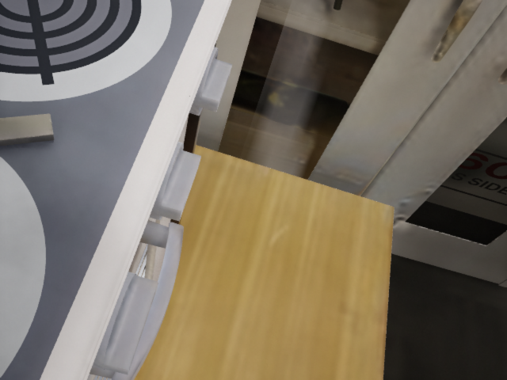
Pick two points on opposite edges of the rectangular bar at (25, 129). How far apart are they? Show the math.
Actual span ≈ 1.0 cm
Opposite edges: (24, 115), (27, 143)
Span in pixels = √((27 - 24)² + (143 - 115)²) = 28 px
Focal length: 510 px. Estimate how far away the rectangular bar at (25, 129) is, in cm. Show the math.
Depth = focal length × actual span / span in pixels = 510 × 1.0 / 28 = 18.2 cm
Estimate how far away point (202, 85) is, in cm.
27.0
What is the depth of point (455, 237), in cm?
111.1
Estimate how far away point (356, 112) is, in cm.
86.4
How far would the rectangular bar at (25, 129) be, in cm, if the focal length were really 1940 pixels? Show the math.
Depth = focal length × actual span / span in pixels = 1940 × 1.0 / 28 = 69.3 cm
